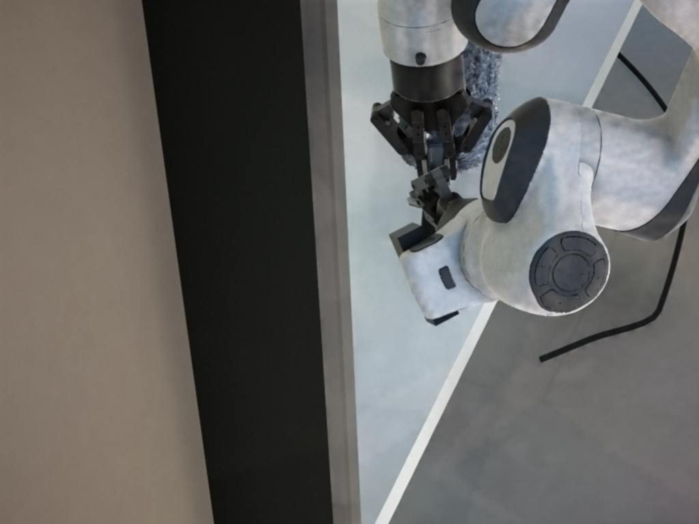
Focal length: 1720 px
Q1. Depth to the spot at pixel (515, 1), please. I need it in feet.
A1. 5.1 feet

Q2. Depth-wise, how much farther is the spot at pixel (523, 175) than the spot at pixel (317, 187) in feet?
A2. 1.5 feet

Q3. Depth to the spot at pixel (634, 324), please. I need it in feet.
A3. 10.0 feet

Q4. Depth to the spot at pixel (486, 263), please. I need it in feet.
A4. 4.8 feet

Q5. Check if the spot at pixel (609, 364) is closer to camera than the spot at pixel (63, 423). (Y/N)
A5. N

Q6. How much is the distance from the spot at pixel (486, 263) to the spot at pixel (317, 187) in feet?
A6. 1.7 feet

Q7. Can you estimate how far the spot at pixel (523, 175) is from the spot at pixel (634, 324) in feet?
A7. 5.5 feet

